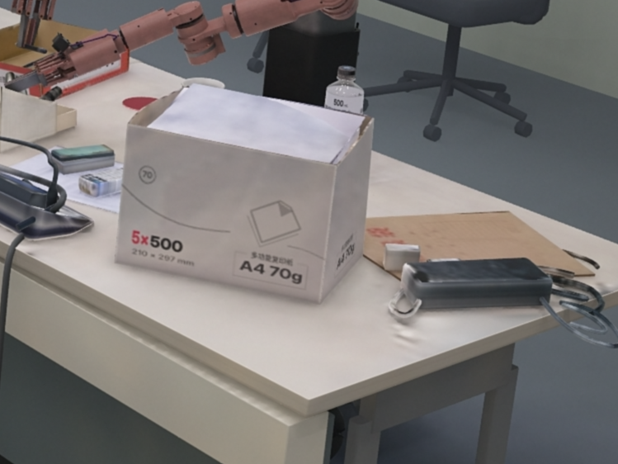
the small white block @ [401, 253] depth estimate	9 feet
the black rectangular box @ [514, 288] depth estimate	9 feet
the green whiteboard eraser @ [68, 157] depth estimate	10 feet
the spot at [586, 268] depth estimate	9 feet
the white cardboard paper box @ [266, 220] depth estimate	8 feet
